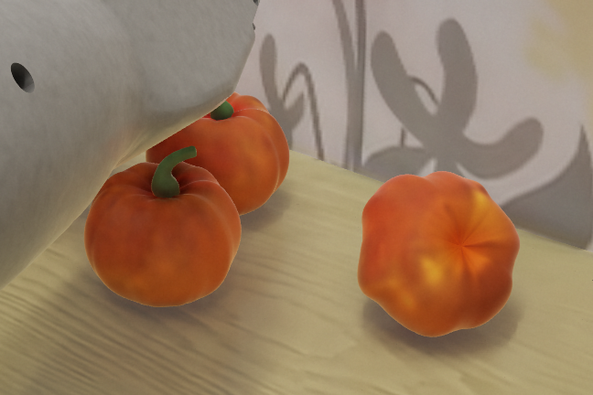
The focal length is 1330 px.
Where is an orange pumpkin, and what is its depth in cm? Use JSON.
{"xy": [157, 250], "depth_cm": 66.6}
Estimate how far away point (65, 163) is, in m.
0.414
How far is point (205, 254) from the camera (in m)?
0.675
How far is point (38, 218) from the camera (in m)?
0.402
